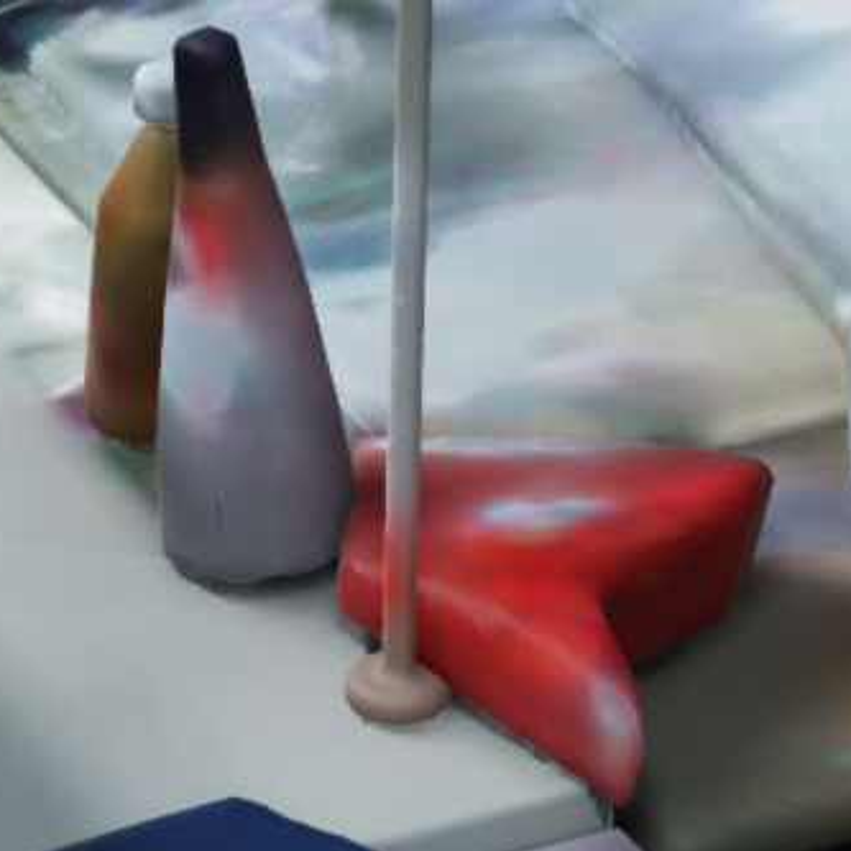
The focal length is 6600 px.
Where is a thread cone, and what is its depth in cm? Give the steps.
Position in the image: (246, 497)
Opposite edges: (242, 54), (260, 579)
Size in pixels = √((260 − 242)² + (579 − 54)²) = 525 px
Actual size ≈ 26.5 cm
Depth = focal length × actual size ÷ size in pixels = 6600 × 26.5 ÷ 525 = 333.1 cm
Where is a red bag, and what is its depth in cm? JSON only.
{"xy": [548, 645], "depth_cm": 314.8}
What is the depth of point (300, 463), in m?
3.26
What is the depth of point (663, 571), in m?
3.23
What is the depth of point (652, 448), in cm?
333.4
